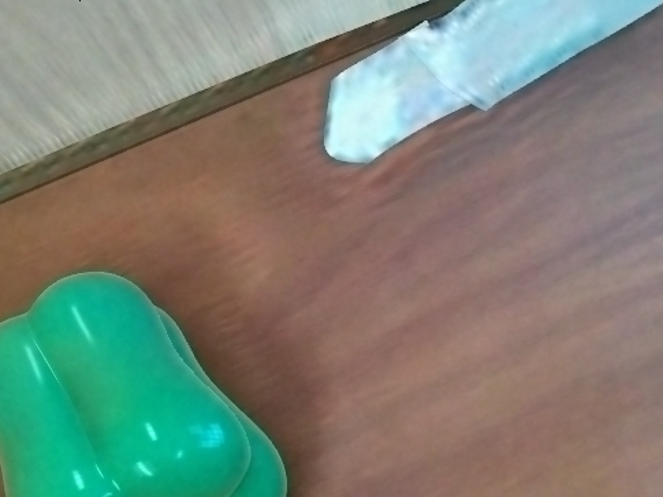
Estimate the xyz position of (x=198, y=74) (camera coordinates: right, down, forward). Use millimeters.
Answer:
(-28, -37, 326)

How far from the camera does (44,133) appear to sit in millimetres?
330

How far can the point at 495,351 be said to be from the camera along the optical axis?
0.287 m

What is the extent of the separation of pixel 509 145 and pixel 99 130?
0.301ft

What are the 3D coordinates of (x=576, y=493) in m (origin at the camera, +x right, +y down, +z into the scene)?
(0.044, 0.044, 0.270)

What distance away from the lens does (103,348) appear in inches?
10.63

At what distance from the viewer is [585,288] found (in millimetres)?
286

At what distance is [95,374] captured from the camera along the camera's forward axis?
0.874ft

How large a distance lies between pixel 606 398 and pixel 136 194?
11.4cm

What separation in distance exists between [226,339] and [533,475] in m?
0.071

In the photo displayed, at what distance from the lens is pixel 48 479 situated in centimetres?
25.5

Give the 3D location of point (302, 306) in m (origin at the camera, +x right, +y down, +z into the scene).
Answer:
(-0.006, 0.012, 0.304)

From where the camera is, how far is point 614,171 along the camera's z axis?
294mm

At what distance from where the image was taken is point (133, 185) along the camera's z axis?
0.330 metres

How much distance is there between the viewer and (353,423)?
11.42 inches

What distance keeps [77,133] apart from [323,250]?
64 mm
